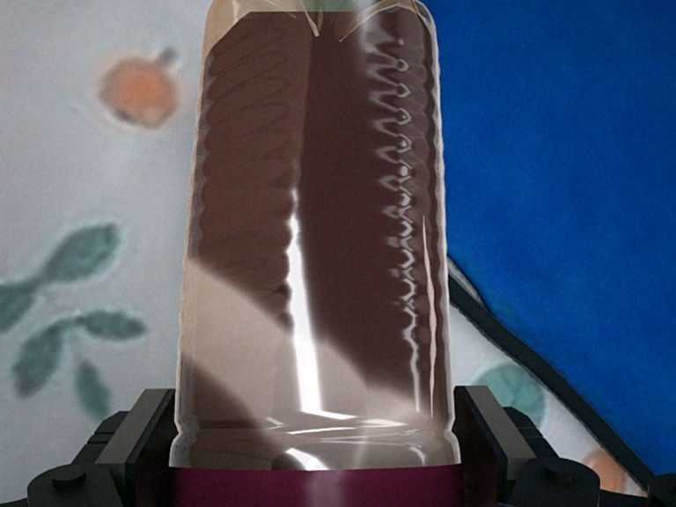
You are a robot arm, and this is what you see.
1. need distance the point at (545, 11) to the point at (81, 259)
[m] Tell me briefly.
Around 0.209 m.
2. Tell me the distance from the camera to the point at (9, 452). [m] Answer in a sentence.
It's roughly 0.203 m from the lens.
3. Which of the two, the point at (73, 365) or the point at (672, 481), is further from the camera? Answer in a sentence.
I'd go with the point at (73, 365).
4. Depth check: is the point at (131, 483) in front of the point at (545, 11) from the camera's point of view?
Yes.
5. What's the depth of the point at (473, 492) in this frame, in m? Tell me briefly.
Estimated at 0.130 m.
6. Find the distance between the point at (473, 492) and the point at (9, 452). [m] Tell me briefly.
Estimated: 0.147 m.
7. Using depth, how far is the point at (73, 365) from the point at (672, 481), in m? Answer in a sentence.
They're about 0.174 m apart.
